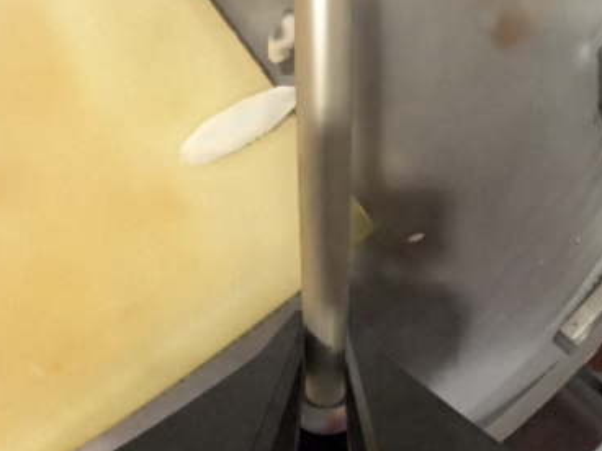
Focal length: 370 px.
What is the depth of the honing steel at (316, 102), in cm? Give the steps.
True span ~ 1.2 cm
Opposite edges: (296, 102), (351, 102)
Span in pixels = 351 - 296 = 55 px
Depth = focal length * true span / span in pixels = 370 * 1.2 / 55 = 8.1 cm
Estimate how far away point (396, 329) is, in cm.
23.8
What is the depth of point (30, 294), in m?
0.124
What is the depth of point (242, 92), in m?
0.130
